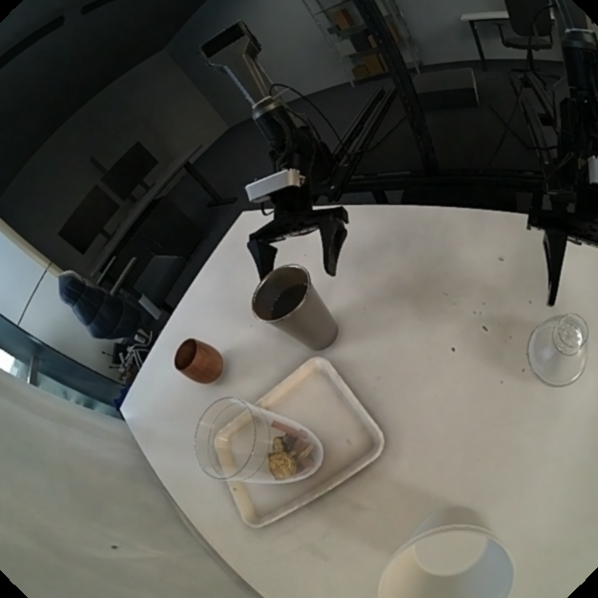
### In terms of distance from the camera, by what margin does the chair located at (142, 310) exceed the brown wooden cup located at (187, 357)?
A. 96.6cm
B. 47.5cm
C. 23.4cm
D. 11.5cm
A. 96.6cm

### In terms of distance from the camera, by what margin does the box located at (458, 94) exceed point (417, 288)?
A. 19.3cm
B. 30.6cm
A. 19.3cm

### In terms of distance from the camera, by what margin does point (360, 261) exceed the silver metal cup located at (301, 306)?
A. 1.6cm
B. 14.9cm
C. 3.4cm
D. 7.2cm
B. 14.9cm

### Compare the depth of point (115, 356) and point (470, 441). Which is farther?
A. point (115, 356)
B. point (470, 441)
A. point (115, 356)

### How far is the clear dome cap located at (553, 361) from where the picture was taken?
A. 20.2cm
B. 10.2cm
A. 20.2cm

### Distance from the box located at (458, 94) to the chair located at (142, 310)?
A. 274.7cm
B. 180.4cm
B. 180.4cm

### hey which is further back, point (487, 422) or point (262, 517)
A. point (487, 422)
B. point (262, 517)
B. point (262, 517)

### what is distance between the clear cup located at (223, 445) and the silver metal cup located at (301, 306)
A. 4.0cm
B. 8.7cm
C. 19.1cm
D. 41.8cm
C. 19.1cm

